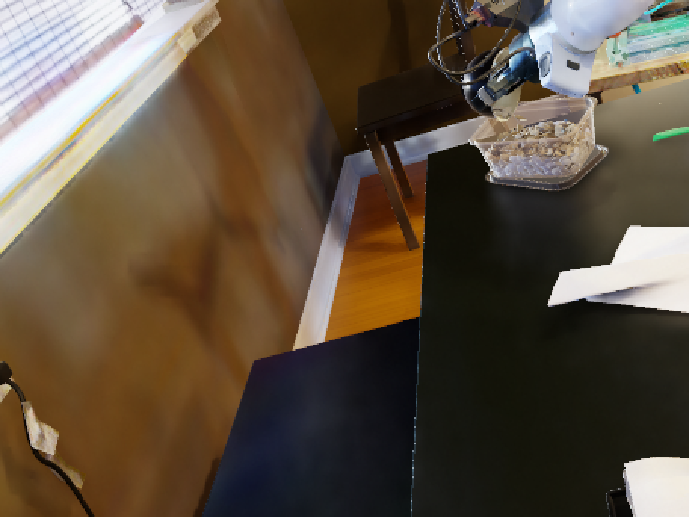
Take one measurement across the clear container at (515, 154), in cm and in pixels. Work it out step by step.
Real size ≈ 18.4 cm
Edge pixels: (471, 143), (593, 135)
Apparent size = √((593 − 471)² + (143 − 135)²) = 122 px
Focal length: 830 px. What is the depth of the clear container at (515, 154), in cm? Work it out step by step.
Distance = focal length × real size / apparent size = 830 × 18.4 / 122 = 125.2 cm
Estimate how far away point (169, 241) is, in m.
1.74
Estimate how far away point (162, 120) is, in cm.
186.5
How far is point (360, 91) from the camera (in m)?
2.88
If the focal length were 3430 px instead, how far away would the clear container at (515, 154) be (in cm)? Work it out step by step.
Distance = focal length × real size / apparent size = 3430 × 18.4 / 122 = 517.3 cm
